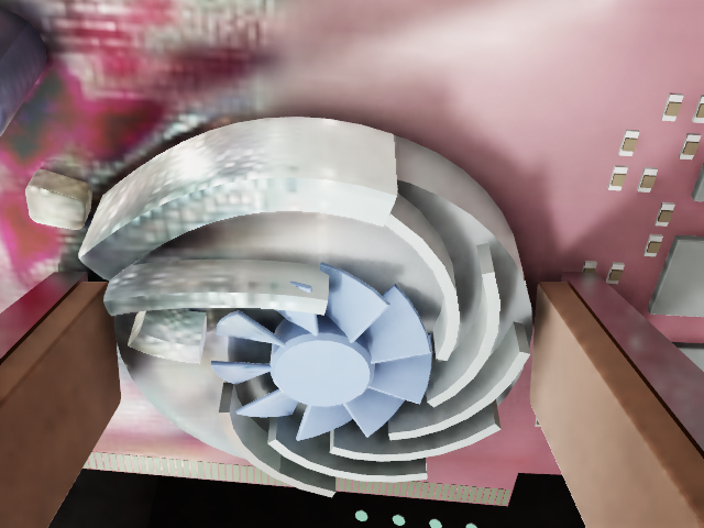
<question>Tell me the distance between the camera and the surface at [103, 482]. (in mm) Answer in a sentence.</question>
<answer>I'd estimate 176mm.</answer>
<question>how far away is the surface at [158, 469] from the camera in this shot
(in mm) Tell me briefly.</question>
<answer>Looks like 117mm.</answer>
<question>Can you measure the surface at [195, 57] to the surface at [14, 168]? (in mm) Tell me briefly.</question>
<answer>About 24mm apart.</answer>
<question>What's the distance to the surface at [14, 168] from the camera position? (in mm) Tell me briefly.</question>
<answer>Approximately 86mm.</answer>
<question>Need depth of the surface at [561, 228] from the camera. (in mm) Tell me briefly.</question>
<answer>90mm, roughly.</answer>
<question>Depth estimate for the surface at [195, 57], please. (in mm) Tell me briefly.</question>
<answer>Roughly 78mm from the viewpoint.</answer>
<question>camera to the surface at [609, 18] distance pls
(in mm) Tell me briefly.</question>
<answer>About 75mm from the camera.</answer>
